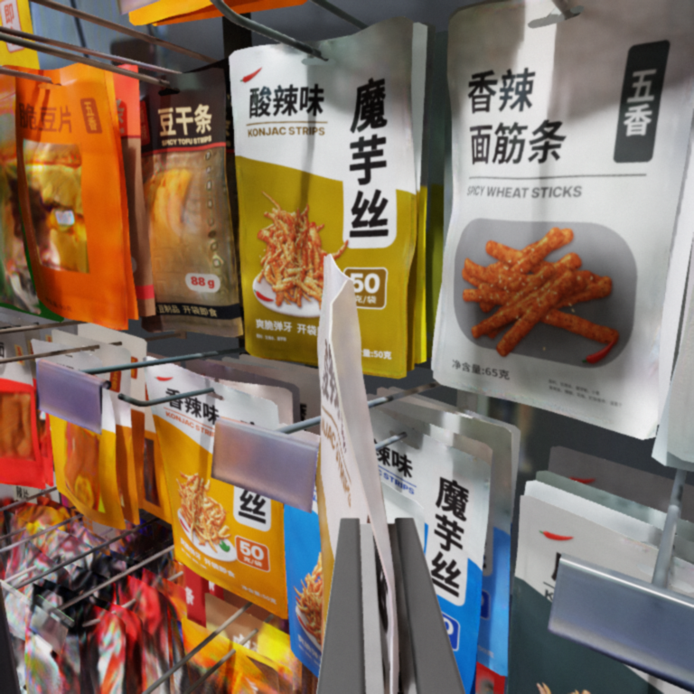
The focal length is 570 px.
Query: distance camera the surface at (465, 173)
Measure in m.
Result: about 0.383 metres
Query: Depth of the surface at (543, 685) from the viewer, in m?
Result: about 0.414 metres
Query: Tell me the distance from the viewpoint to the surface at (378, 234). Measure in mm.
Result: about 438 millimetres
